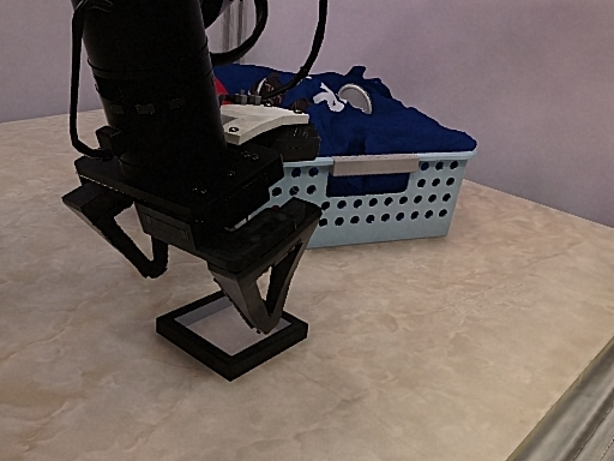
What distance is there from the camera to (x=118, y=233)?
1.302 ft

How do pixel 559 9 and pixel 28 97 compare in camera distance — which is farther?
pixel 28 97

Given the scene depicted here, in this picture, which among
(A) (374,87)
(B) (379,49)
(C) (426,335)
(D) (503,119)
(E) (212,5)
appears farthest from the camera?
(B) (379,49)

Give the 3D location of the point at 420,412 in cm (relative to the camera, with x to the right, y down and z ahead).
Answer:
(6.5, 10.4, 37.6)

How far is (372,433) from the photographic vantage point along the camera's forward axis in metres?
0.36

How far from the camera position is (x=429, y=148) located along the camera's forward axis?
1.922 ft

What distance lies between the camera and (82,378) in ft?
1.23

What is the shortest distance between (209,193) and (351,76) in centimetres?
49.7

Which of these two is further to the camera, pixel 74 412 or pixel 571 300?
pixel 571 300

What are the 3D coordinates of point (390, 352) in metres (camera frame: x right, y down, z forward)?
(0.054, 0.079, 0.428)

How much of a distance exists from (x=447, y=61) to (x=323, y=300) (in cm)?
49.0

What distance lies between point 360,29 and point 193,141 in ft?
2.18

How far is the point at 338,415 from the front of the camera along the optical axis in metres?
0.37

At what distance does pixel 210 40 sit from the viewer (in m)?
1.06

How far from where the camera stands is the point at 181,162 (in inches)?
12.70

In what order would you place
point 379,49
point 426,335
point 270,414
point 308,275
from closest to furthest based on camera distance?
point 270,414, point 426,335, point 308,275, point 379,49

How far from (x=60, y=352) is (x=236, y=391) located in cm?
11.1

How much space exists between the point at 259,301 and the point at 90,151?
0.12 m

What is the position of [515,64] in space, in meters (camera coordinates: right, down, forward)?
(0.252, -0.201, 0.795)

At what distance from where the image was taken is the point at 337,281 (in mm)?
509

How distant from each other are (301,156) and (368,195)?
0.495 feet

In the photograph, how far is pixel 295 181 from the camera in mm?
515

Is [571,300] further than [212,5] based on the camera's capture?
Yes
